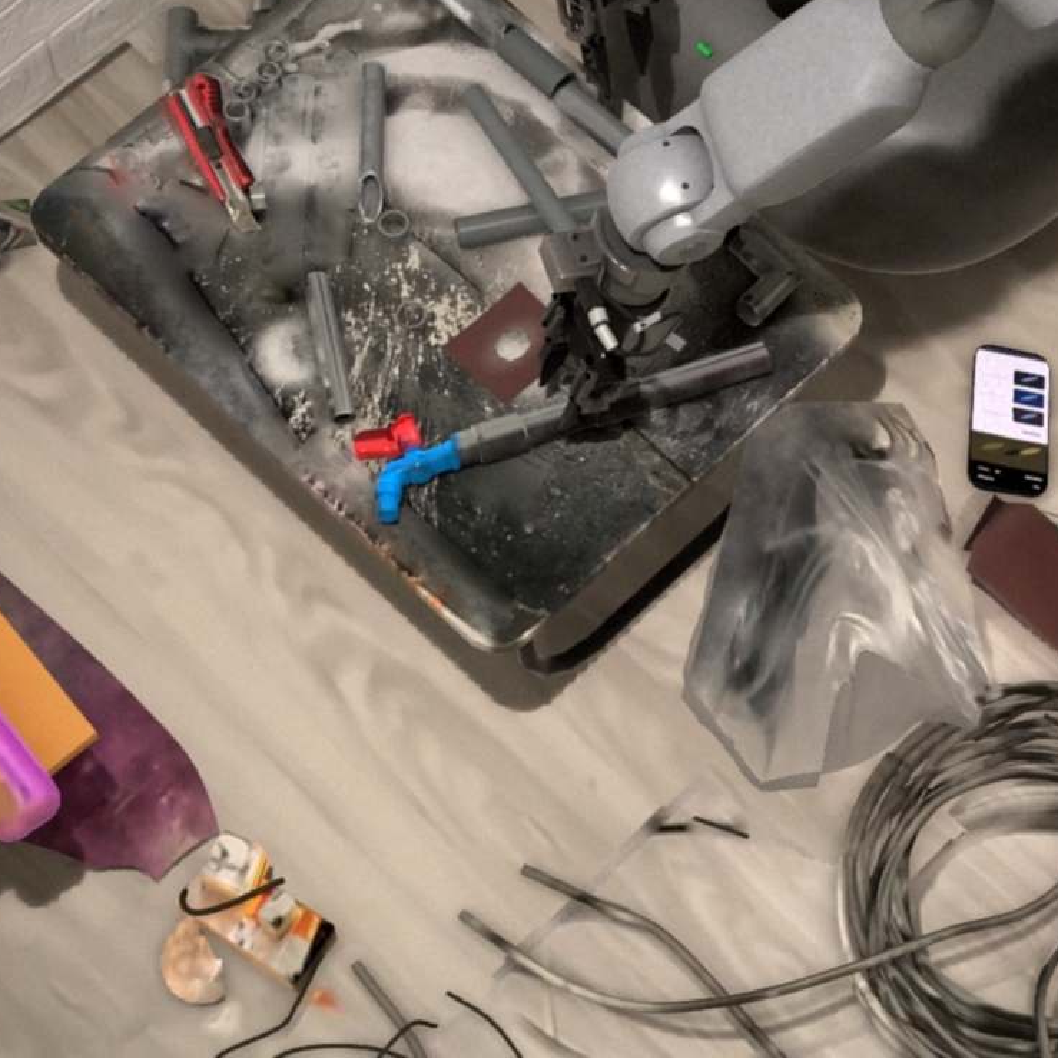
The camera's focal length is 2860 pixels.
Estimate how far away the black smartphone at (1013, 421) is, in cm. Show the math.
Real size ≈ 7.6 cm
Opposite edges: (969, 419), (1049, 423)
Apparent size = sqrt((1049 - 969)^2 + (423 - 419)^2) = 80 px
Depth = focal length * real size / apparent size = 2860 * 7.6 / 80 = 271.7 cm
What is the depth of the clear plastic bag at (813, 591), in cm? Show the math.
Real size ≈ 25.1 cm
Opposite edges: (697, 623), (958, 553)
Apparent size = sqrt((958 - 697)^2 + (623 - 553)^2) = 270 px
Depth = focal length * real size / apparent size = 2860 * 25.1 / 270 = 265.9 cm
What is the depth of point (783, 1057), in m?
2.458
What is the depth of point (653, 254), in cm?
211.8
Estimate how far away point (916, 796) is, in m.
2.544
